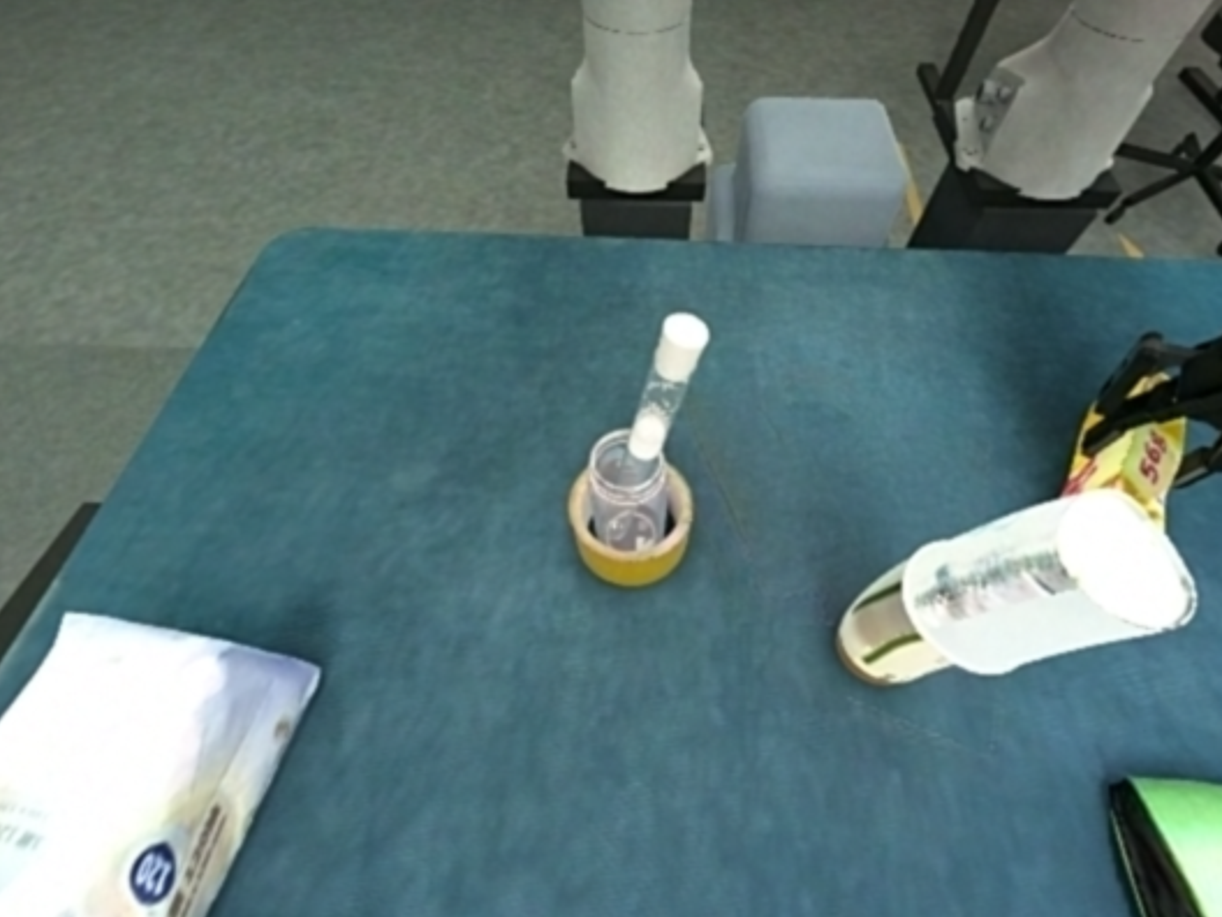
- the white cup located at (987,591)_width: 61 mm.
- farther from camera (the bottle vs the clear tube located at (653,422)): The bottle.
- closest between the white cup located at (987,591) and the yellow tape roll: The white cup.
